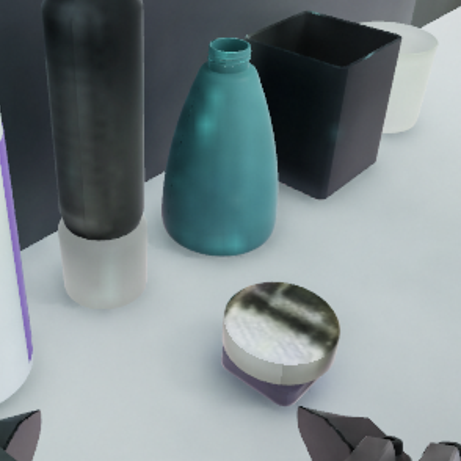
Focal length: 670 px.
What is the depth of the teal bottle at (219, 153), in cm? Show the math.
Actual span ~ 14.4 cm
Edges: (219, 39), (219, 257)
Span in the image = 257 - 39 = 218 px
Distance from the camera = focal length * actual span / span in the image = 670 * 14.4 / 218 = 44.3 cm
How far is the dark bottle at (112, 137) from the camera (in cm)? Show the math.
Actual span ~ 5.0 cm
Edges: (53, 140), (144, 136)
Span in the image = sqrt((144 - 53)**2 + (140 - 136)**2) = 91 px
Distance from the camera = focal length * actual span / span in the image = 670 * 5.0 / 91 = 36.8 cm
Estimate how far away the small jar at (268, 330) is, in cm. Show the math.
Actual span ~ 6.2 cm
Edges: (227, 302), (327, 370)
Span in the image = sqrt((327 - 227)**2 + (370 - 302)**2) = 121 px
Distance from the camera = focal length * actual span / span in the image = 670 * 6.2 / 121 = 34.3 cm
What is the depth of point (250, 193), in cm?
43.7
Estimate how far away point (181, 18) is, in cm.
46.9
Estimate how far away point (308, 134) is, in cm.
49.8
